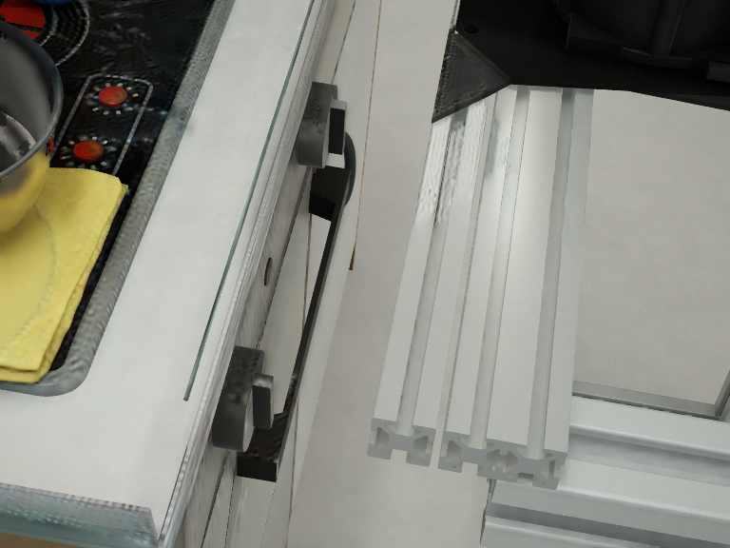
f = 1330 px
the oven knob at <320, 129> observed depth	25.5 in.
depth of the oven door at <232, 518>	25.4 in.
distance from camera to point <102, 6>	24.4 in.
